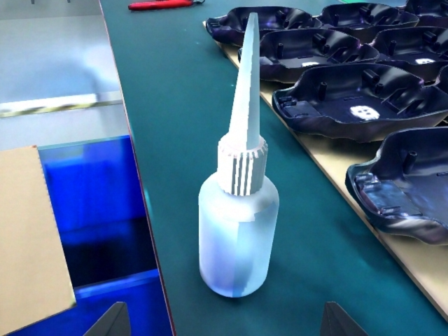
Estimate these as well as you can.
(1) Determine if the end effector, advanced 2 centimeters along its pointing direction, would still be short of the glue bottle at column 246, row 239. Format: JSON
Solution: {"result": true}
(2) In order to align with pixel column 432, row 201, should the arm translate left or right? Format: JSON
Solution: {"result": "right"}
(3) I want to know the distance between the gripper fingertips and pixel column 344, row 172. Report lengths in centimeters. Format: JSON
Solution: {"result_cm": 15.8}
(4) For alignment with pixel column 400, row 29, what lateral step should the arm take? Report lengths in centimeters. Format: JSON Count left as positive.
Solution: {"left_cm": -19.1}
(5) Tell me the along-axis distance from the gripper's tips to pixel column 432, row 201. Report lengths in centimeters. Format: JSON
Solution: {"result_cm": 10.0}
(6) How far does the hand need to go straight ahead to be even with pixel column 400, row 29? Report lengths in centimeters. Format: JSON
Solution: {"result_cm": 34.3}
